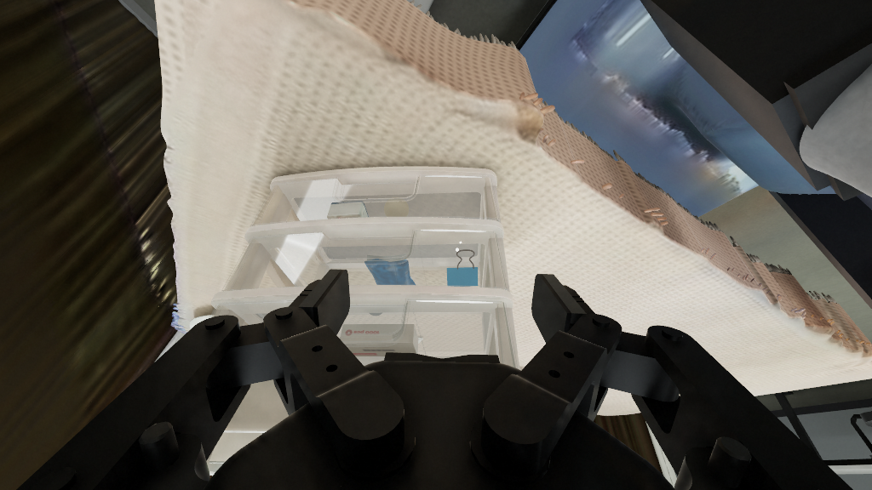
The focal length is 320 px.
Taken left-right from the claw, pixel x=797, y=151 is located 11.9 in to the right.
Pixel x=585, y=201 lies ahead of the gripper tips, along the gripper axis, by 7.1 in.
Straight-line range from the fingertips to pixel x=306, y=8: 7.6 in.
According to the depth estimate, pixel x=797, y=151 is 10.7 in from the camera.
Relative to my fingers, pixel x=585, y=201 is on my right.
